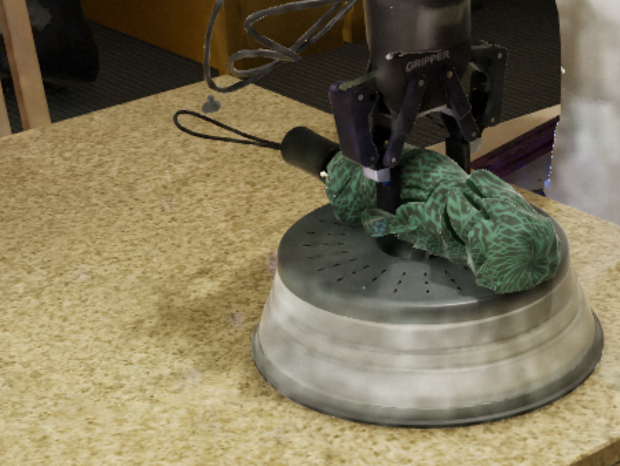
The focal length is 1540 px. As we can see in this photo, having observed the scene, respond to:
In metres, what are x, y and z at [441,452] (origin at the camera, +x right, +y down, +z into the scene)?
(0.087, 0.146, 1.020)

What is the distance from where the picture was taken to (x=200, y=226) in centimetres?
138.7

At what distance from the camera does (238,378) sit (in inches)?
44.33

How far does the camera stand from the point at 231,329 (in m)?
1.199

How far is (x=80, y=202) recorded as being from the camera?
1.454m

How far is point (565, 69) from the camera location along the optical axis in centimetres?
152.9

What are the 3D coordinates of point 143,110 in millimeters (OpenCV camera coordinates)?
(-182, -134, 1687)

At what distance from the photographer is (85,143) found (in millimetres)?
1601

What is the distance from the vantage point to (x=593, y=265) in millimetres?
1267

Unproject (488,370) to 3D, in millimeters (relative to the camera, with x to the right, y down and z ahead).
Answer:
(121, 93, 1048)

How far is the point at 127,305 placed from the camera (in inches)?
49.08

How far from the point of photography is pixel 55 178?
151.6 cm

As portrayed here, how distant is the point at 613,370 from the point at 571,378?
0.141 feet
